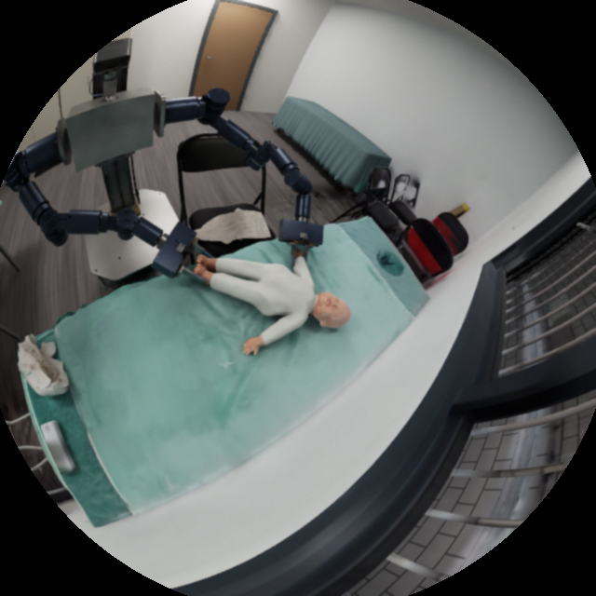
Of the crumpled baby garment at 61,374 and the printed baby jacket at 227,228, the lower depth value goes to the crumpled baby garment.
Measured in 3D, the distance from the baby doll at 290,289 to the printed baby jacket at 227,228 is 616 mm.
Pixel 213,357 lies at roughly 559 mm from the camera.
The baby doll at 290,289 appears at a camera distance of 625 mm.
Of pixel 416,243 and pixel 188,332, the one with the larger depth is pixel 416,243.
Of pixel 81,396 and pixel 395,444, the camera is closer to pixel 395,444.
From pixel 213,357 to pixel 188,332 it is 99 mm.
